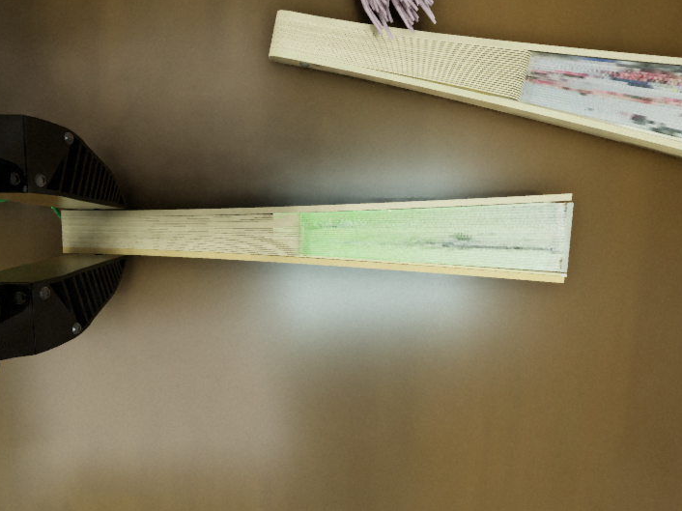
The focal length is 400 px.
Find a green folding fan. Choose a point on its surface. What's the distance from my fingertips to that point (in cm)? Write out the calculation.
Where the fingertips would meet: at (97, 231), depth ≈ 17.7 cm
Green folding fan: at (352, 241), depth ≈ 16.2 cm
Ahead = object depth - fingertip depth = 16.2 - 17.7 = -1.5 cm
Right of the fingertips ≈ 11.1 cm
Down from the fingertips ≈ 0.5 cm
Straight-line distance = sqrt(ahead^2 + right^2 + down^2) = sqrt((-1.5)^2 + 11.1^2 + 0.5^2) = 11.2 cm
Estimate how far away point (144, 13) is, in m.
0.179
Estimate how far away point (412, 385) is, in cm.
18.5
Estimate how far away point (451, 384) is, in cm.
18.3
